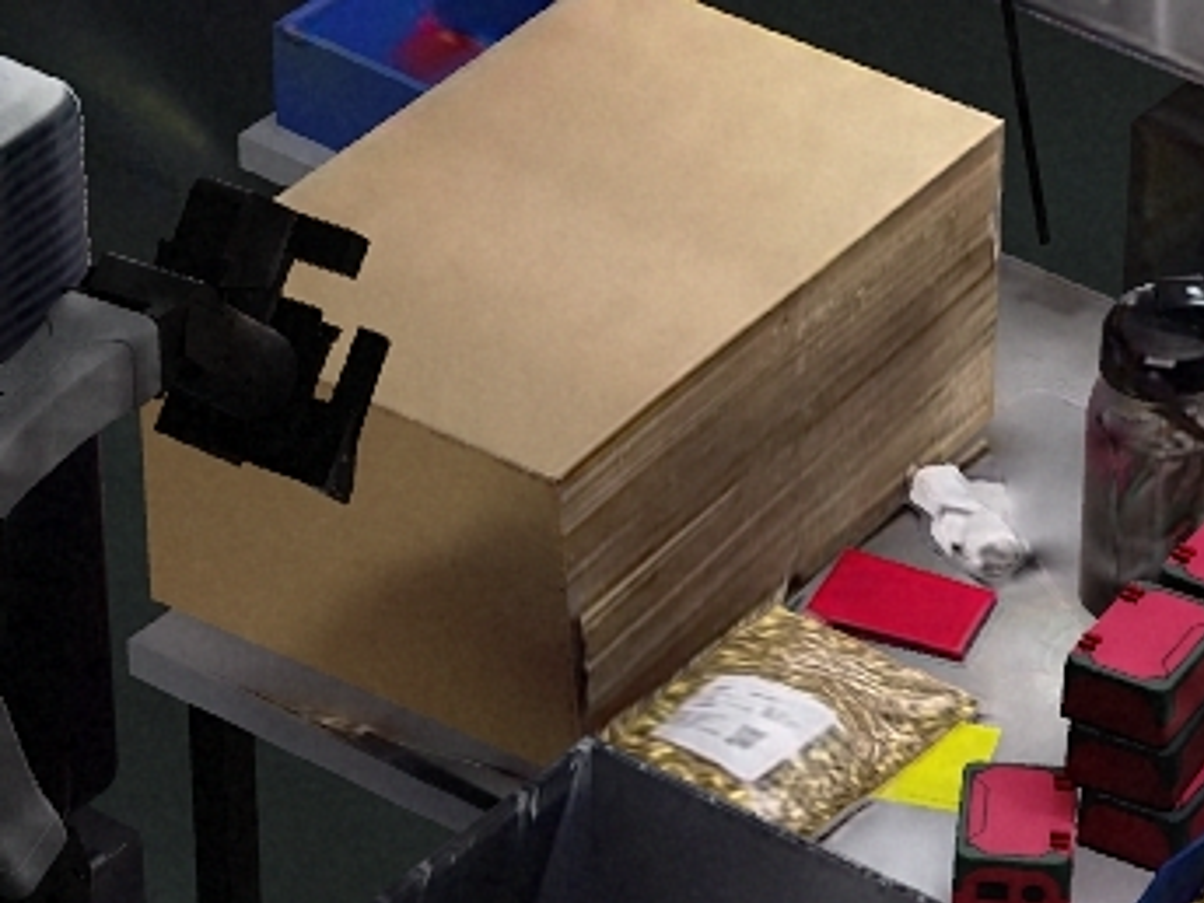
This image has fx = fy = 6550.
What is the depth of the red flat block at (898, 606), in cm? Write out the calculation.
True span ≈ 11.2 cm
Opposite edges: (823, 584), (979, 631)
Apparent span = √((979 − 823)² + (631 − 584)²) = 163 px
Distance = focal length × true span ÷ apparent span = 6550 × 11.2 ÷ 163 = 450.1 cm
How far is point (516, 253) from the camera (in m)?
4.18
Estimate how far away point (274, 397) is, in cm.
391.2
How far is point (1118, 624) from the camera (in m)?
4.05
